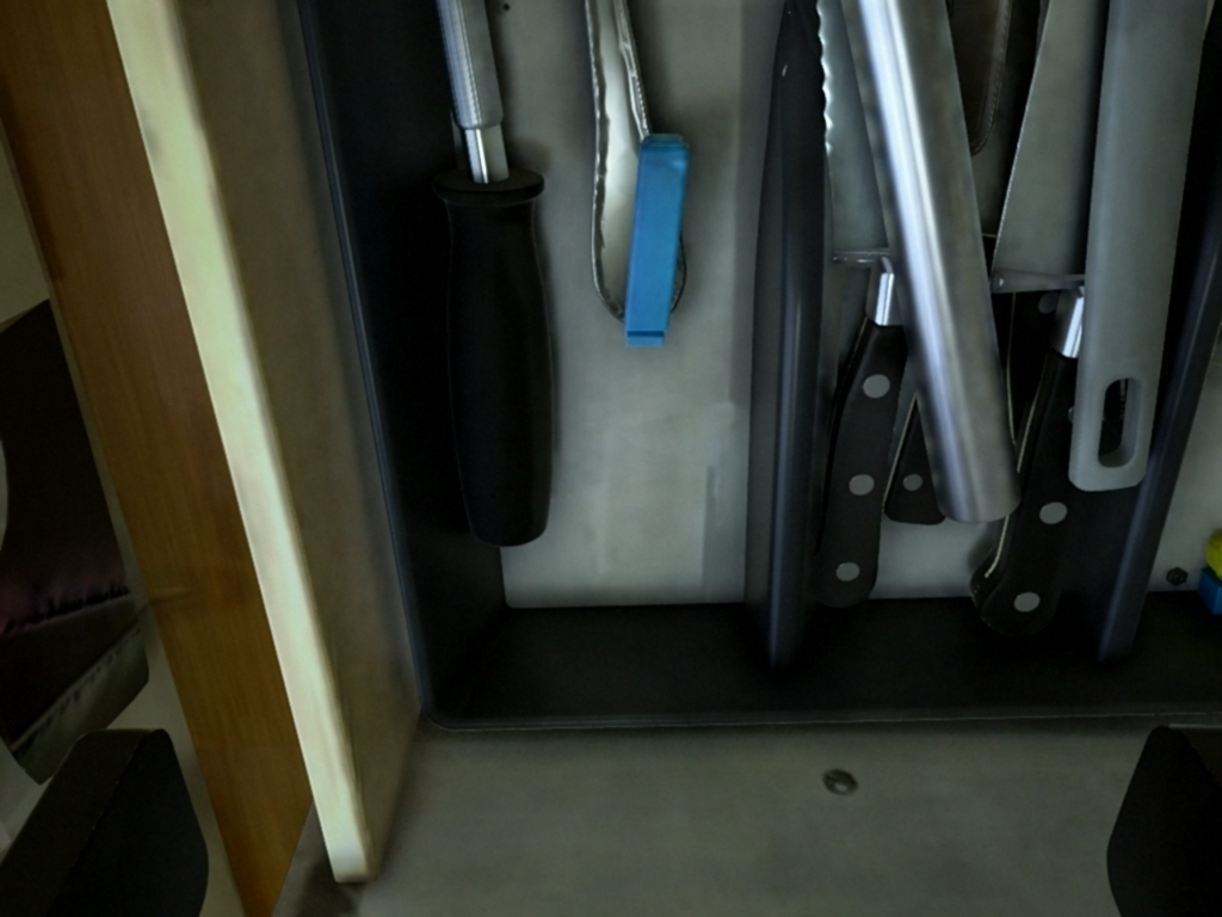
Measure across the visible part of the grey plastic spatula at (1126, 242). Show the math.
Real span ≈ 2.0 cm
Opposite edges: (1088, 239), (1175, 248)
Span in pixels = sqrt((1175 - 1088)^2 + (248 - 239)^2) = 87 px
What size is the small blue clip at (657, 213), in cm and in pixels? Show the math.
Real span ≈ 5.7 cm
Opposite edges: (646, 346), (665, 133)
Span in pixels = sqrt((665 - 646)^2 + (346 - 133)^2) = 214 px
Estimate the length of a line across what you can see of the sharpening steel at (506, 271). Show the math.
Real span ≈ 2.4 cm
Opposite edges: (448, 274), (540, 270)
Span in pixels = sqrt((540 - 448)^2 + (274 - 270)^2) = 92 px
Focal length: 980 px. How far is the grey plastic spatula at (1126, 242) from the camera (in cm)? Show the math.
Depth = focal length * real span / span in pixels = 980 * 2.0 / 87 = 22.5 cm
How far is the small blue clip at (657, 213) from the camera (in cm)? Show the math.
Depth = focal length * real span / span in pixels = 980 * 5.7 / 214 = 26.1 cm
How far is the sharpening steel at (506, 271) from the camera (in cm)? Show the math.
Depth = focal length * real span / span in pixels = 980 * 2.4 / 92 = 25.6 cm
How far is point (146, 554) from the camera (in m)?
1.198
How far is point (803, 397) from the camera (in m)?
0.267
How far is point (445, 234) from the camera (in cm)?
26.5
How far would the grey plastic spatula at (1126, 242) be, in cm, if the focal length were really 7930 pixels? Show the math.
Depth = focal length * real span / span in pixels = 7930 * 2.0 / 87 = 182.3 cm
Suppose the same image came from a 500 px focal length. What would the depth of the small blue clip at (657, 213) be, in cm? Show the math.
Depth = focal length * real span / span in pixels = 500 * 5.7 / 214 = 13.3 cm
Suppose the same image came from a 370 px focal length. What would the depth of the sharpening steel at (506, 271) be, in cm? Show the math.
Depth = focal length * real span / span in pixels = 370 * 2.4 / 92 = 9.7 cm
